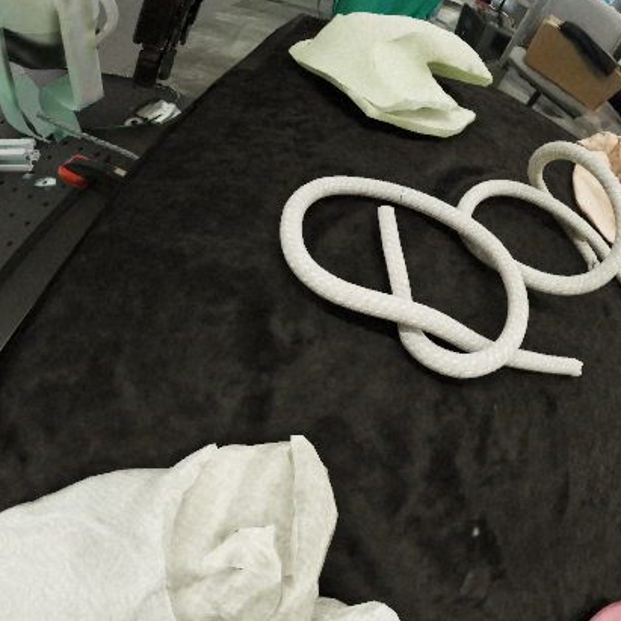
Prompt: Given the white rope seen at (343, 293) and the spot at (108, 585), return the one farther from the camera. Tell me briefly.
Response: The white rope seen at (343, 293) is the farther one.

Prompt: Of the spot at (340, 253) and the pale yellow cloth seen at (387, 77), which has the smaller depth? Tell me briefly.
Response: The closer one is the spot at (340, 253).

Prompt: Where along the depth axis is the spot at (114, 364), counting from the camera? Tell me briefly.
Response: The depth is 18.6cm.

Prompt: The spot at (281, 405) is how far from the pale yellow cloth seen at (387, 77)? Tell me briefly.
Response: 27.5cm

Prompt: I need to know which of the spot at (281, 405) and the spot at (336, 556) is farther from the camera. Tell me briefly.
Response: My answer is the spot at (281, 405).

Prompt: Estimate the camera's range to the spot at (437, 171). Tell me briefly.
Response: Around 31.0cm.

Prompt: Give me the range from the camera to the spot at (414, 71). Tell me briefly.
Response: It's about 31.7cm away.

